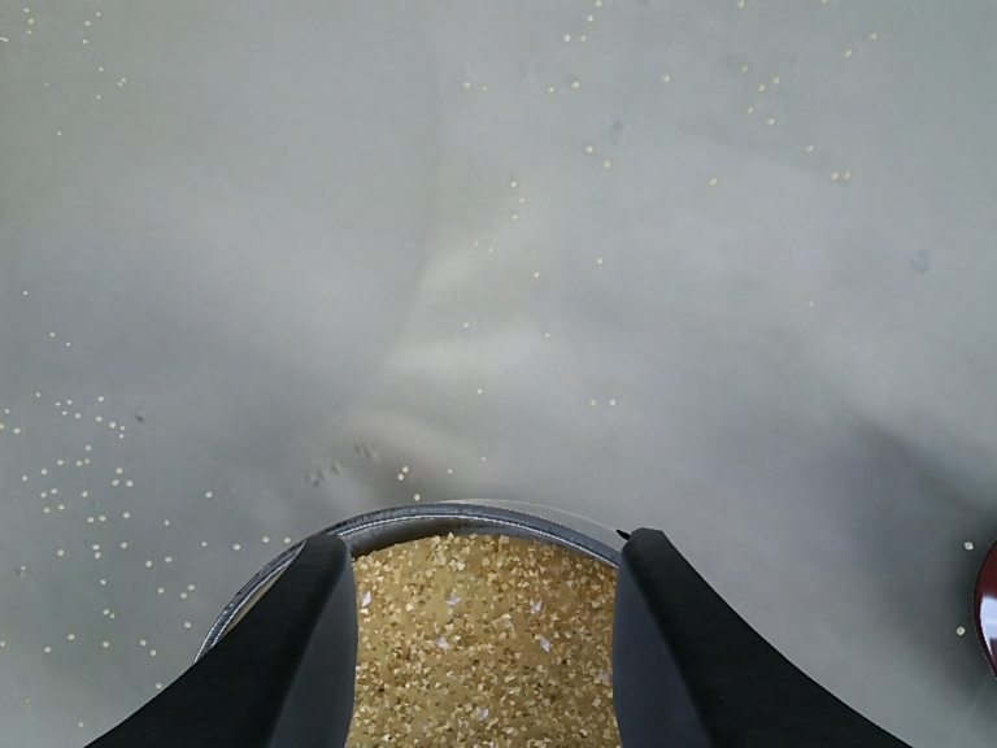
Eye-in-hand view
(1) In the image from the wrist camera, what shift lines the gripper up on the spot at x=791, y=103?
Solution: Right by 7.1 centimeters, up by 5.1 centimeters.
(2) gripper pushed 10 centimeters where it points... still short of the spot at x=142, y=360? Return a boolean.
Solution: True
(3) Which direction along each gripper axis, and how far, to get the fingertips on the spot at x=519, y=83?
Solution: Right by 0.9 centimeters, up by 5.3 centimeters, forward by 14.3 centimeters.
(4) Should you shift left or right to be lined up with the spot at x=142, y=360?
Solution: Left.
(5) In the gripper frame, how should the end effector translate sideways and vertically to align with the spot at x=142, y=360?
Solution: Left by 10.4 centimeters, down by 2.8 centimeters.
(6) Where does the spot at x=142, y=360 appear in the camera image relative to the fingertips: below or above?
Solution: Above.
